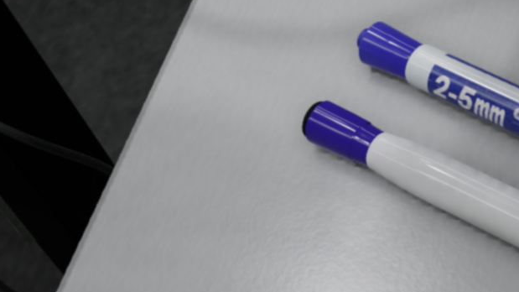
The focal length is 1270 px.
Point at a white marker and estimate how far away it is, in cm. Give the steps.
Pixel: (432, 171)
Endpoints: (474, 225), (497, 179)
Span in the image = √((497 - 474)² + (225 - 179)²) = 51 px
Actual span ≈ 1.9 cm
Depth = focal length × actual span / span in the image = 1270 × 1.9 / 51 = 47.3 cm
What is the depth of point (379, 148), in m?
0.486
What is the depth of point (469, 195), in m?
0.461
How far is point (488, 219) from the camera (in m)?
0.457
